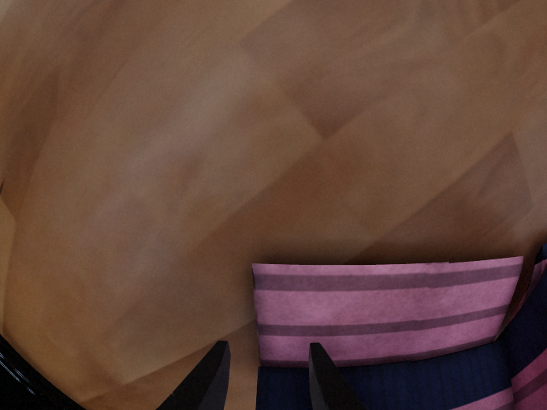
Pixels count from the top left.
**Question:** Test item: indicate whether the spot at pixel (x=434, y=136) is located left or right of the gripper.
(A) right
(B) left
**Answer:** (A) right

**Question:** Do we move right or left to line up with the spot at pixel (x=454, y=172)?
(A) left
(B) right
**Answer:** (B) right

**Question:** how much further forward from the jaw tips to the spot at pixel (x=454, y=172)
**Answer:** 14 millimeters

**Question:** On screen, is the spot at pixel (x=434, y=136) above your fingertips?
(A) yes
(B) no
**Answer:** (A) yes

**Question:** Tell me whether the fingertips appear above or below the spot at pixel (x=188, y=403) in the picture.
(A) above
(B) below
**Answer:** (A) above

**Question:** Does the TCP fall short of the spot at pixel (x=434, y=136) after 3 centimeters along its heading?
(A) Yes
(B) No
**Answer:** (B) No

